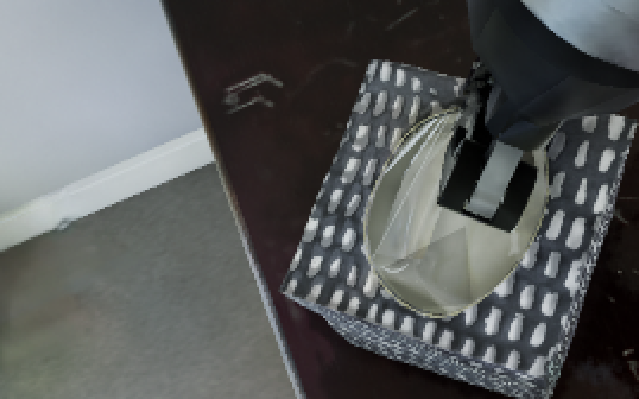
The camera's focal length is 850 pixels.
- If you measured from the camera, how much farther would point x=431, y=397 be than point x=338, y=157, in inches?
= 3.4
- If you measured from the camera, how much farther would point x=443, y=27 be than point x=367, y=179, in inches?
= 6.4
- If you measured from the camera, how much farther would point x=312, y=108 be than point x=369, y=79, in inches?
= 6.0
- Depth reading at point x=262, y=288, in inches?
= 19.3
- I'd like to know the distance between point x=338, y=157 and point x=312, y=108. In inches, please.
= 6.5
